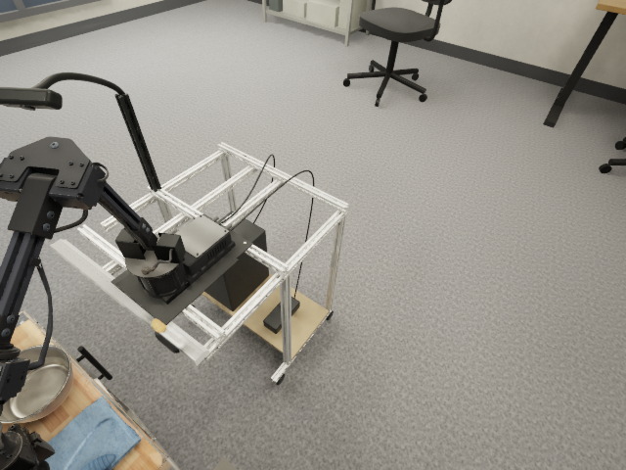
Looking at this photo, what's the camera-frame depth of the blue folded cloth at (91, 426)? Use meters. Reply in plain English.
I'd say 0.5 m.

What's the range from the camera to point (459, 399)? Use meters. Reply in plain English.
Estimated at 1.2 m.

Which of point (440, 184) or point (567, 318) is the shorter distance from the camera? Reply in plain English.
That's point (567, 318).

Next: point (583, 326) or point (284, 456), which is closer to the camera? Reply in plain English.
Looks like point (284, 456).

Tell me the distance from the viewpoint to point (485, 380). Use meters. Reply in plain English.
I'd say 1.2 m.

